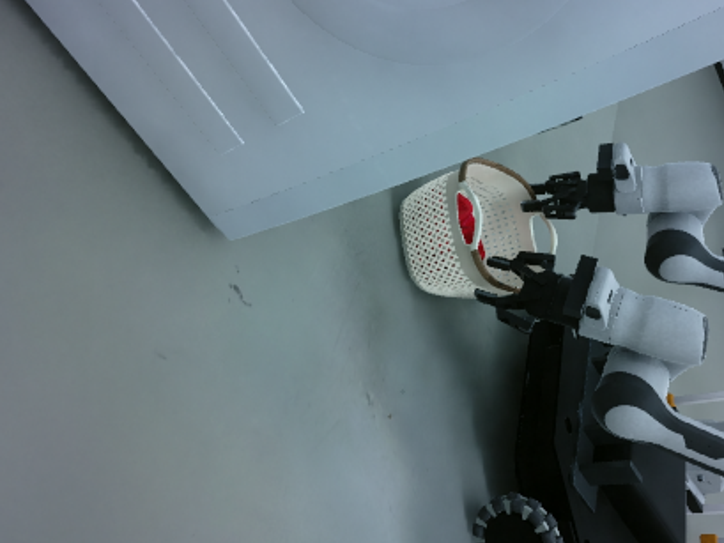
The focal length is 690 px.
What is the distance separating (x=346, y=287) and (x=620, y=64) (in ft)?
1.940

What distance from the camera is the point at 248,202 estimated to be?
79.7 cm

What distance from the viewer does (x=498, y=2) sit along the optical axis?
0.548 meters

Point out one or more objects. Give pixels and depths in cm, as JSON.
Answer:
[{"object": "laundry basket", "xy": [505, 181], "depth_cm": 128.6}]

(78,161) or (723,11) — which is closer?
(723,11)

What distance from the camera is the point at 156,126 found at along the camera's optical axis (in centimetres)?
76.9

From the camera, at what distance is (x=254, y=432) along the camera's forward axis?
2.785ft

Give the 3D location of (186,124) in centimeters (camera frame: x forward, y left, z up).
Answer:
(75.2, 19.0, 16.0)

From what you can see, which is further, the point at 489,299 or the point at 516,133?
the point at 489,299

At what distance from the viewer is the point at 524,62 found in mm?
575

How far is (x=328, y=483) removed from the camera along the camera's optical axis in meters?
0.926

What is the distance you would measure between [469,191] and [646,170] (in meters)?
0.361

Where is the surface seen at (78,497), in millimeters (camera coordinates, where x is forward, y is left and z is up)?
(665, 271, -217)

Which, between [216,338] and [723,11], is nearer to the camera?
[723,11]

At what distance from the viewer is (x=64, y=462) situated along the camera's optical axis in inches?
26.10

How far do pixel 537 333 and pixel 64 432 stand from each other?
3.183 ft

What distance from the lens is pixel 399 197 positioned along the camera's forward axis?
1235mm

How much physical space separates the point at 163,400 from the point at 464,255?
0.541 m
